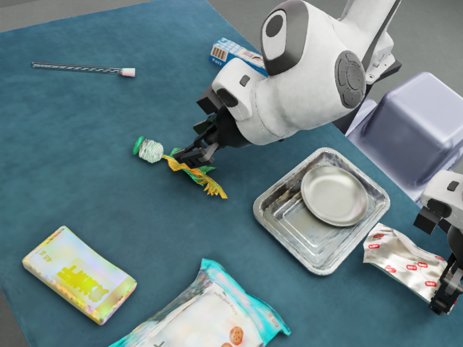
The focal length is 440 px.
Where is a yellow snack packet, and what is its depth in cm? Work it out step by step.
Position in the image: (97, 275)
Opposite edges: (40, 243), (120, 305)
Size in pixels = √((120 - 40)² + (305 - 243)²) = 101 px
Physical size ≈ 15.1 cm
Distance from the camera = focal length · physical size / size in pixels = 440 · 15.1 / 101 = 65.8 cm
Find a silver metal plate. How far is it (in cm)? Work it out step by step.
Position in the image: (330, 196)
Opposite edges: (309, 170), (360, 221)
Size in pixels = √((360 - 309)² + (221 - 170)²) = 72 px
Physical size ≈ 13.6 cm
Distance from the camera = focal length · physical size / size in pixels = 440 · 13.6 / 72 = 83.1 cm
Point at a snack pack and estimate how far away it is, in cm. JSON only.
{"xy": [421, 266], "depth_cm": 67.7}
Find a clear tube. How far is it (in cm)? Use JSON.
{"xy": [52, 66], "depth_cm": 88.3}
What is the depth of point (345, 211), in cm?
83.3
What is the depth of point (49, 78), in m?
0.878
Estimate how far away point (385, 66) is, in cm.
114.7
